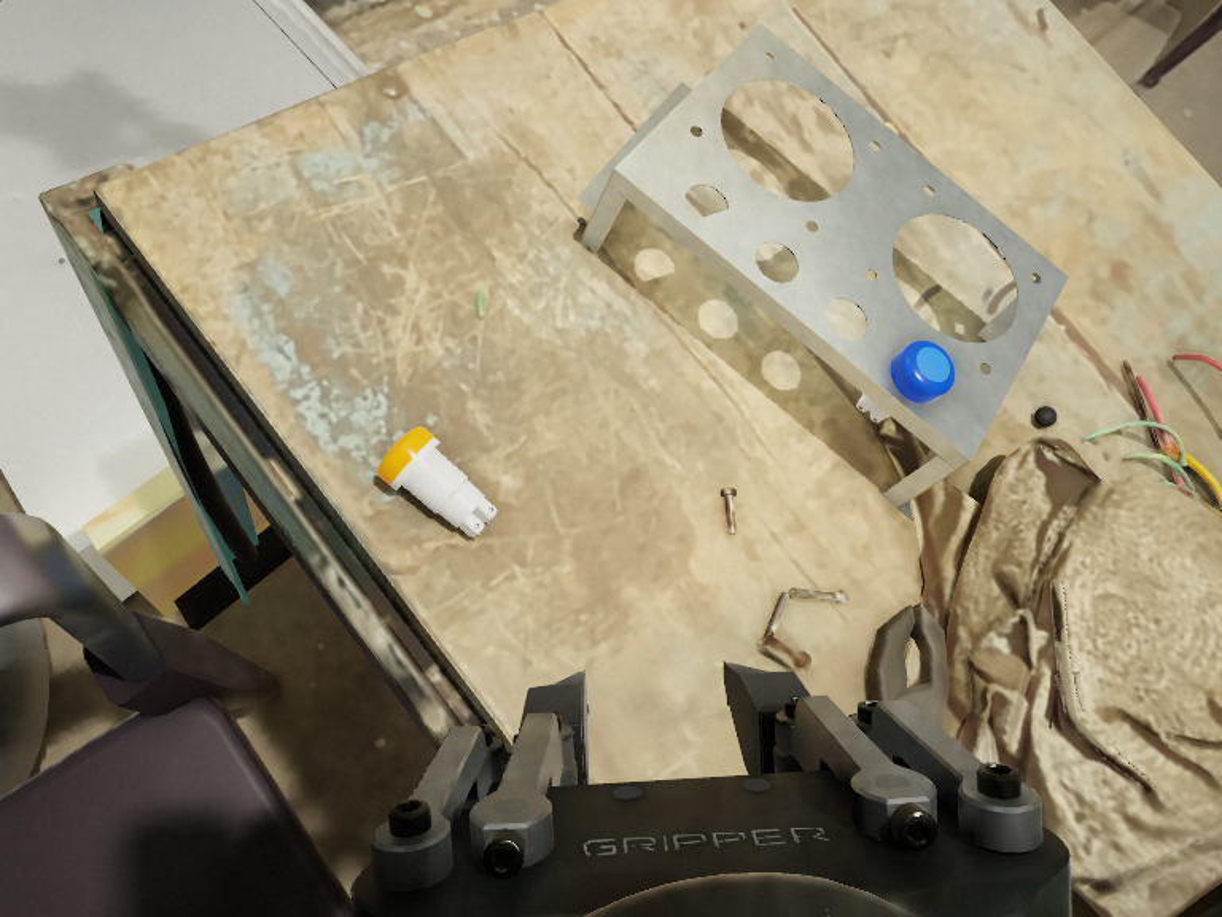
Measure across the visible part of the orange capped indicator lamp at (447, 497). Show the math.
Actual size ≈ 5.0 cm
Edge pixels: (394, 444), (482, 531)
Apparent size = √((482 - 394)² + (531 - 444)²) = 124 px
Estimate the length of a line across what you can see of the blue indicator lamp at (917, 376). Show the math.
Actual size ≈ 2.7 cm
Edge pixels: (901, 393), (944, 350)
Apparent size = √((944 - 901)² + (393 - 350)²) = 61 px
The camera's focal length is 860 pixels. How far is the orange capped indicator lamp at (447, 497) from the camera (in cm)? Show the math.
Depth = focal length · actual size / apparent size = 860 · 5.0 / 124 = 34.7 cm
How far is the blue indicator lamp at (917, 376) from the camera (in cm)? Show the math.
Depth = focal length · actual size / apparent size = 860 · 2.7 / 61 = 38.1 cm
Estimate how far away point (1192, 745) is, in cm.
35.7
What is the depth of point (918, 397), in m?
0.38
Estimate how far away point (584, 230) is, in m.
0.43
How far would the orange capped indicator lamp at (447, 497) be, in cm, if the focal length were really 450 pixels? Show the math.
Depth = focal length · actual size / apparent size = 450 · 5.0 / 124 = 18.1 cm
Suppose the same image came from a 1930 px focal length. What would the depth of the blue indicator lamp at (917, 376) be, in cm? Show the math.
Depth = focal length · actual size / apparent size = 1930 · 2.7 / 61 = 85.4 cm
